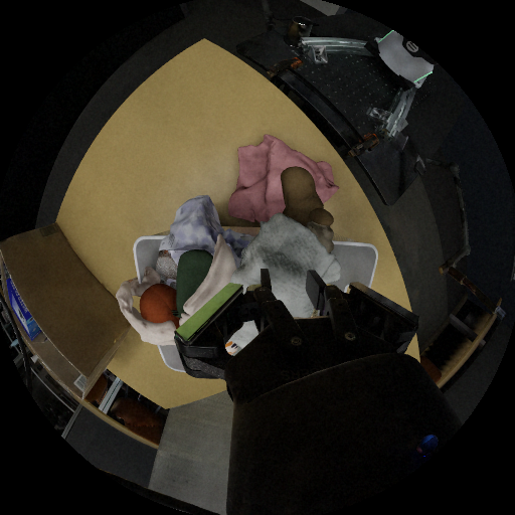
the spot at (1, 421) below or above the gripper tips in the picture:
Below.
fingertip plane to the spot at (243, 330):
2.4 cm.
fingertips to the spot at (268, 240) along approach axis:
3.2 cm.
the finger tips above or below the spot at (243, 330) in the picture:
Above.
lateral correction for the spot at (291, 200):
0.6 cm right.
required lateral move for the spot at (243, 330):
Left.
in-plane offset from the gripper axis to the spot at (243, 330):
4.5 cm left; 8.6 cm down.
